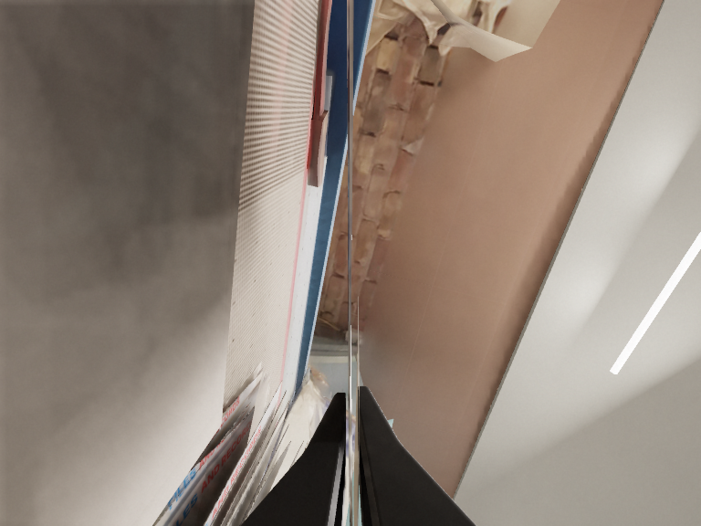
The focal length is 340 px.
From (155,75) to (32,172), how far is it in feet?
0.232

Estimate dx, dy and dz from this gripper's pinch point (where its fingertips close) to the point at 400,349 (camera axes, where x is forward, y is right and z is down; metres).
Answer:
(1.717, 0.270, 0.423)

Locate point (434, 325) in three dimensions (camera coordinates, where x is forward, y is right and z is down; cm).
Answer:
(174.2, 43.8, 32.5)

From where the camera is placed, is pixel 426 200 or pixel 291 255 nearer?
pixel 291 255

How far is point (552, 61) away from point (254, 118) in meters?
1.421

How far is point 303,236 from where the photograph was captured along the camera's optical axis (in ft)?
2.006

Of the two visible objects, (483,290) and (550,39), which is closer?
(550,39)

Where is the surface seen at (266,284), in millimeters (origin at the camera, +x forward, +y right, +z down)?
(465, -116, 30)

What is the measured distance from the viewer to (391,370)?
187.4cm

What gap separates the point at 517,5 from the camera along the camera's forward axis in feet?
2.750

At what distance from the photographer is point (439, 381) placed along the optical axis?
1.830 meters

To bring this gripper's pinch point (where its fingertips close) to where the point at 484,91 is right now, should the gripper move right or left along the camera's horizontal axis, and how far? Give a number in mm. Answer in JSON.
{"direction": "right", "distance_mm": 525}

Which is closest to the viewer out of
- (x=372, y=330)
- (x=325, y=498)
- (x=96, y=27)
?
(x=325, y=498)

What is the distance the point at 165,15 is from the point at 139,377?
0.184 meters

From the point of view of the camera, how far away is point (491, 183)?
1461 mm

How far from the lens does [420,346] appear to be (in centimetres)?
179.5

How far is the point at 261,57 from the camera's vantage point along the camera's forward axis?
0.302m

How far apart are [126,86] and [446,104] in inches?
55.99

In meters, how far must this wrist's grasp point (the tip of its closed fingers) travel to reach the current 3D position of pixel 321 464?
0.041

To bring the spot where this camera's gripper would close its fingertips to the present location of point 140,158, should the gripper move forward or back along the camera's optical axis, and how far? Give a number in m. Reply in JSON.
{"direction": "forward", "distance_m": 0.045}

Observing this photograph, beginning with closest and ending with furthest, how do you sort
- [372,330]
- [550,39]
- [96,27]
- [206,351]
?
[96,27], [206,351], [550,39], [372,330]

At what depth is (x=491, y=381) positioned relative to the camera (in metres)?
1.769

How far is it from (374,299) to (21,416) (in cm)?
167.0

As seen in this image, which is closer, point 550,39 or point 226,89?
point 226,89

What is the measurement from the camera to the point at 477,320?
5.532 feet

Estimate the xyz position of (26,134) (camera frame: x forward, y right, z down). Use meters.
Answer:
(0.107, -0.103, -0.041)

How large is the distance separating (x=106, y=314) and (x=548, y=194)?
1.637 m
